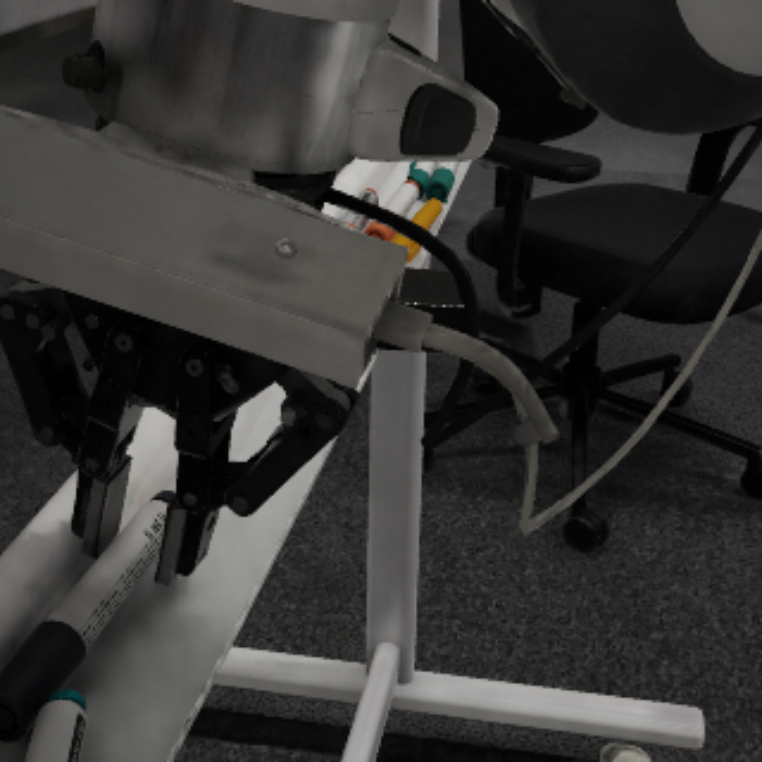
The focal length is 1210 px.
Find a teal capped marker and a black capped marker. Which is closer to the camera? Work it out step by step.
Teal capped marker: pixel (60, 736), depth ≈ 36.7 cm
Black capped marker: pixel (108, 591), depth ≈ 43.7 cm
Compare the depths: 36.7 < 43.7
Answer: teal capped marker
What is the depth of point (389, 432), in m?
1.337
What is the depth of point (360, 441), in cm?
228.9
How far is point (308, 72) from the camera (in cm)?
34.0
